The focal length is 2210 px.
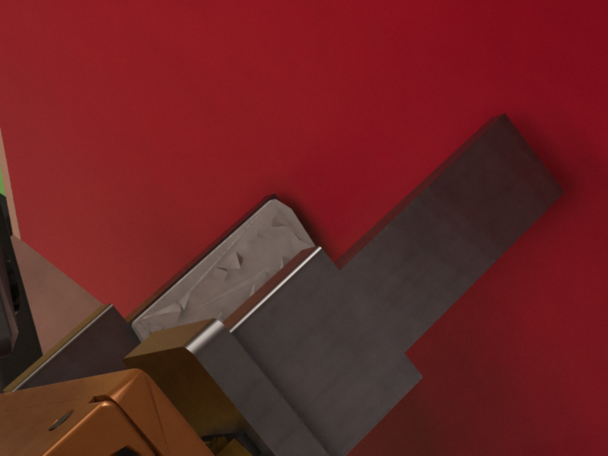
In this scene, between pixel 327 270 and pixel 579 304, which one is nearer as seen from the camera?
pixel 327 270

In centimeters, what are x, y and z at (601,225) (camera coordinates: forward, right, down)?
(36.8, 5.0, 0.0)

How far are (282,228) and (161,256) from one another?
71 mm

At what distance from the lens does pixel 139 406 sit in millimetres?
285

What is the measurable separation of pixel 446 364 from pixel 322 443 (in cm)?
11.3

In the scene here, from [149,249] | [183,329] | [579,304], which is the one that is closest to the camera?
[183,329]

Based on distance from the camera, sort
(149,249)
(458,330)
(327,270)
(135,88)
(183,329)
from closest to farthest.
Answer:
(183,329), (327,270), (458,330), (135,88), (149,249)

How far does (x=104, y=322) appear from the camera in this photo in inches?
16.25

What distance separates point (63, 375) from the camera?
1.340 ft

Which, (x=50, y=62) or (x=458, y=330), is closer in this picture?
(x=458, y=330)

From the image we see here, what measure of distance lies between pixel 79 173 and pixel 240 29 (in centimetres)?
9.9

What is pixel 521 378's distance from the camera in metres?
0.41

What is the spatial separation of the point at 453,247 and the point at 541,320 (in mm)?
66

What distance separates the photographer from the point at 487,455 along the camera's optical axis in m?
0.44

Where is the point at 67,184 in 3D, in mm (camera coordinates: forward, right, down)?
(505, -54, -10)

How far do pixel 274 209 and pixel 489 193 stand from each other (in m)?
0.09

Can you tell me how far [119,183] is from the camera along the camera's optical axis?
1.588 feet

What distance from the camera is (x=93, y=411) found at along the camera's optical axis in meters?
0.28

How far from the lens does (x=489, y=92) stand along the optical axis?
36.8 cm

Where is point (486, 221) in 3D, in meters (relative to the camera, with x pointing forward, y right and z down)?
(0.339, 0.028, -0.001)

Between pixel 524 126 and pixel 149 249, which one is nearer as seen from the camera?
pixel 524 126

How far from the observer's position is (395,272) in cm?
33.1

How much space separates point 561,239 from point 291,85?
0.06m
